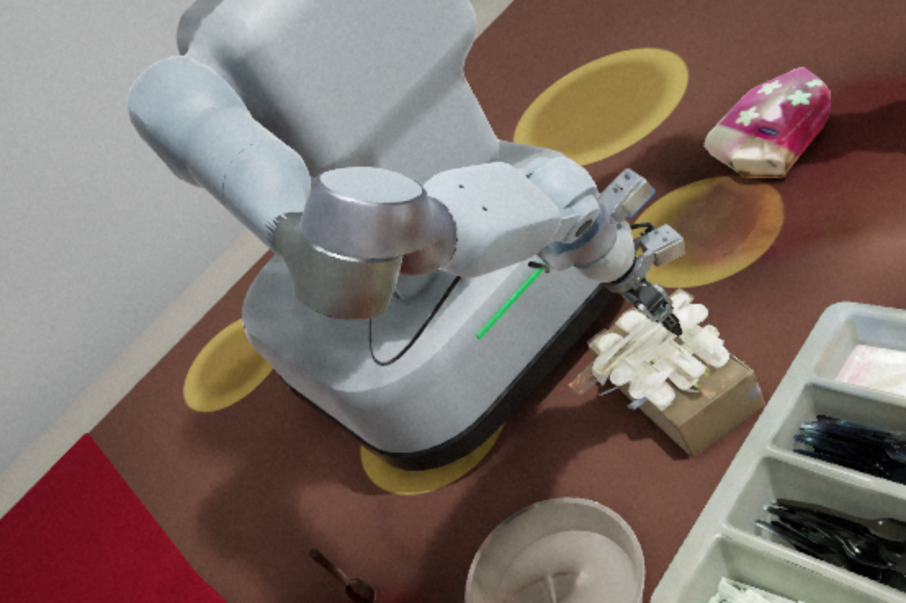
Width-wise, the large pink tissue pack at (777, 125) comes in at 0.21 m.
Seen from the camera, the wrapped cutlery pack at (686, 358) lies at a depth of 1.15 m.
